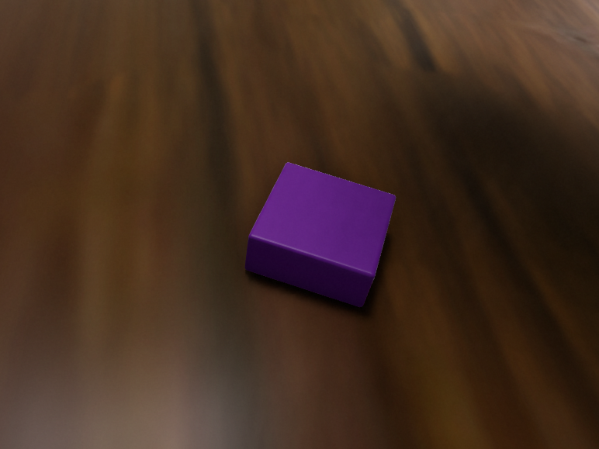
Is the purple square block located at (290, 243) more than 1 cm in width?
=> yes
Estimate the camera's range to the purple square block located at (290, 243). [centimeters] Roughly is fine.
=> 11 cm
